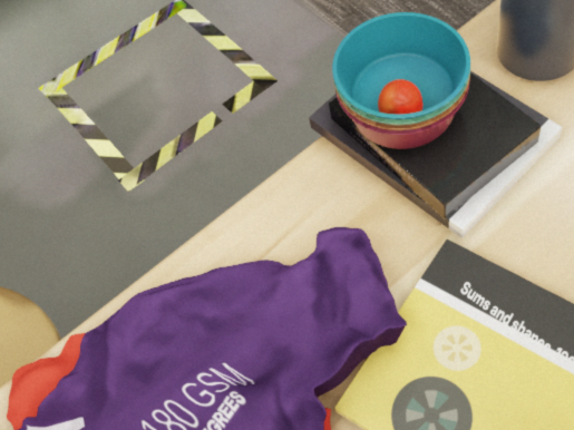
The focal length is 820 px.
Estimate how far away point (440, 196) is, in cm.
74.0
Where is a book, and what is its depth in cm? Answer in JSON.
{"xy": [474, 212], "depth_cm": 75.8}
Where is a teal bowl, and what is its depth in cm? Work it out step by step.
Pixel: (446, 69)
Edge pixels: (332, 66), (470, 66)
Size in pixels = 470 - 332 = 138 px
True size: about 12.3 cm
Depth = focal length * true size / size in pixels = 820 * 12.3 / 138 = 73.1 cm
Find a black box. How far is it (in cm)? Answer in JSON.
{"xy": [443, 179], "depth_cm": 74.9}
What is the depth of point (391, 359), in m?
0.702
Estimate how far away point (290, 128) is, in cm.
215.2
